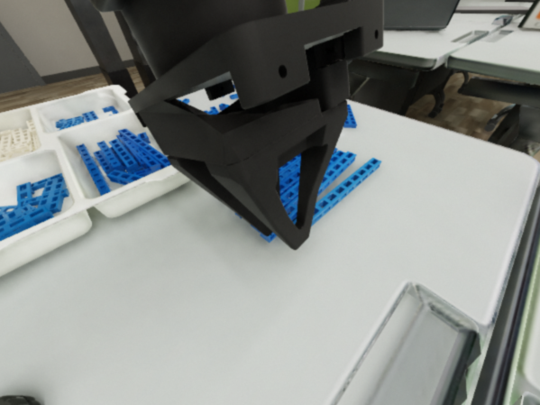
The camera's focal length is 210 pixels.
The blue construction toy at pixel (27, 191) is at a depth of 18.5 cm.
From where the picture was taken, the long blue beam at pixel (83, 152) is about 22.2 cm away.
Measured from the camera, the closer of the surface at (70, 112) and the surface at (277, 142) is the surface at (277, 142).
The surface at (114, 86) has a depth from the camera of 31.5 cm.
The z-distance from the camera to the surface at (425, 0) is 64.1 cm.
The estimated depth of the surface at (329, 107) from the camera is 8.2 cm.
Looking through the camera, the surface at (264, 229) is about 14.1 cm away.
